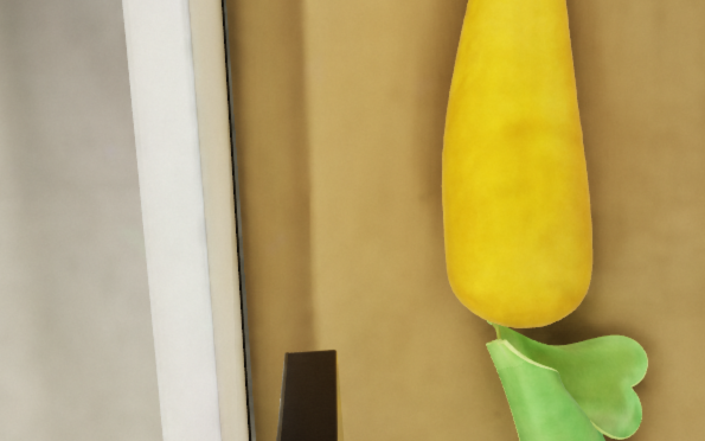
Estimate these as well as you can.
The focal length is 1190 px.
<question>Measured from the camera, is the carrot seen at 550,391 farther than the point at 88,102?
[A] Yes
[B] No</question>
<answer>B</answer>
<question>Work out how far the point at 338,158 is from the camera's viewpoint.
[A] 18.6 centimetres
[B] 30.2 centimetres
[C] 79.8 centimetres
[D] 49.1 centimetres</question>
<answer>B</answer>
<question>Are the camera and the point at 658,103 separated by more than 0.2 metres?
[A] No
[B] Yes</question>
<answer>B</answer>
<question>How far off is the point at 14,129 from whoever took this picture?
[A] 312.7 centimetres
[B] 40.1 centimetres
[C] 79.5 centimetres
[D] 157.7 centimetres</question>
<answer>C</answer>
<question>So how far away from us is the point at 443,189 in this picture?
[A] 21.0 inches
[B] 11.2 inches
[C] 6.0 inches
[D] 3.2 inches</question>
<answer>B</answer>
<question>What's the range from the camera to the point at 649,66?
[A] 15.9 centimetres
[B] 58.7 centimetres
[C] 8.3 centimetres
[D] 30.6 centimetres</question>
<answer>D</answer>
